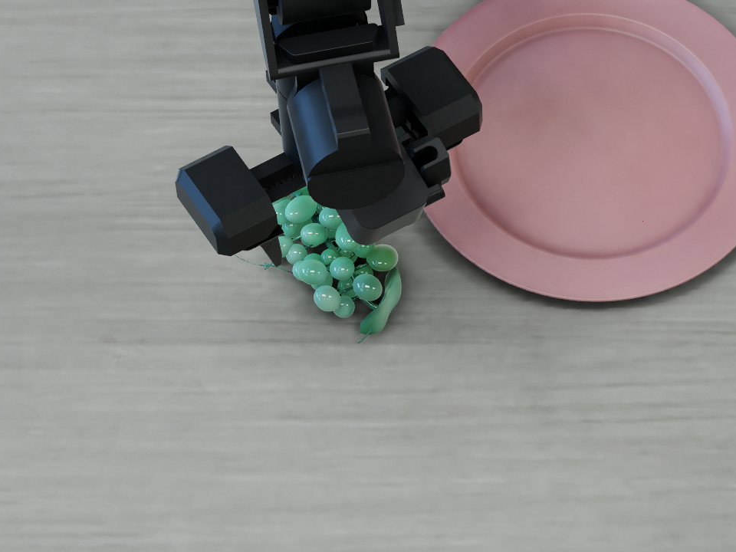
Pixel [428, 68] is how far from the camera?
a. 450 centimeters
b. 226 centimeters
b
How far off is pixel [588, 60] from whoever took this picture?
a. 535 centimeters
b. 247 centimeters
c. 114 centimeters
b
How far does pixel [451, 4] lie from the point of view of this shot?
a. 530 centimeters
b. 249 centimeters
b
